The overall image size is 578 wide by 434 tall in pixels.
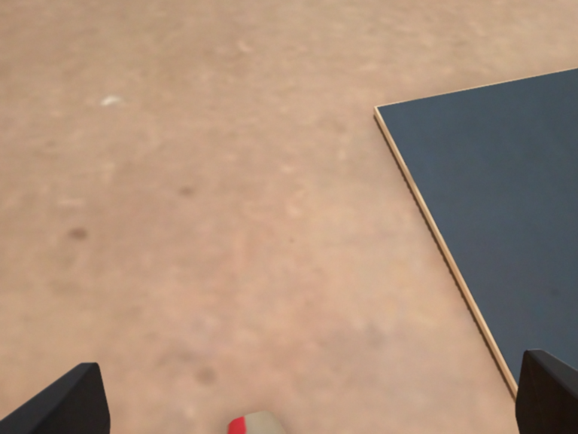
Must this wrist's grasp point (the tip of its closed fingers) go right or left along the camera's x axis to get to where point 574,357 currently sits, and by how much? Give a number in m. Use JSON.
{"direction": "right", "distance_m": 0.084}

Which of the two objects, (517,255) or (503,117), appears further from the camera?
(503,117)

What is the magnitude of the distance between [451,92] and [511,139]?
3.3 cm

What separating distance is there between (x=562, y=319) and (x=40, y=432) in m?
0.178

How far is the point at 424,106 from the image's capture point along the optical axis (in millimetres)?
281

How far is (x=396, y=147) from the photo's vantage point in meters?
0.267

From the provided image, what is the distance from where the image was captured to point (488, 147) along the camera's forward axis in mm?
267

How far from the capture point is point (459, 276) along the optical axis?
231 millimetres

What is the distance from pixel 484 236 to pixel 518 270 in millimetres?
17

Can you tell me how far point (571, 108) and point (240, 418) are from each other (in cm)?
18.6

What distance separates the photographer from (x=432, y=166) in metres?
0.261

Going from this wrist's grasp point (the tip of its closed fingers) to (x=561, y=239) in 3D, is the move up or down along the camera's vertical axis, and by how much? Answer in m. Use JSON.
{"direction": "up", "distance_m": 0.020}

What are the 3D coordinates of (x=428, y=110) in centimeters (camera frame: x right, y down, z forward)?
(5.7, -4.3, 27.9)

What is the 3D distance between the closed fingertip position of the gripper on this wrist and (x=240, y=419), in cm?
8.2

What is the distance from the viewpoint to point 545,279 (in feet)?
0.752

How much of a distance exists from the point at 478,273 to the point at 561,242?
0.033 metres

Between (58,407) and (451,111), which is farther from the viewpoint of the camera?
(451,111)

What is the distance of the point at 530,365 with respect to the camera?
10.8cm

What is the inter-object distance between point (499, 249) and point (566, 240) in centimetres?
2.4

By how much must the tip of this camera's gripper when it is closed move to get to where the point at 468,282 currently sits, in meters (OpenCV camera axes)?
(0.056, -0.006, 0.113)

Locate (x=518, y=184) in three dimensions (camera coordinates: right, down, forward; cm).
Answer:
(8.5, -1.2, 25.5)

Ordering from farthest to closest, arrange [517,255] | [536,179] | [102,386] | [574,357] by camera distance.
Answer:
[536,179] > [517,255] > [574,357] > [102,386]

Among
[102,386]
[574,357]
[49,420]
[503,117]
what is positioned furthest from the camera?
[503,117]

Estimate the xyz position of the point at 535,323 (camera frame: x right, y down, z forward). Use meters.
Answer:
(0.079, 0.034, 0.219)

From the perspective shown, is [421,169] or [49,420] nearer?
[49,420]

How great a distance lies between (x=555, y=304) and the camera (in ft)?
0.733

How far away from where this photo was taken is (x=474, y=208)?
248 millimetres
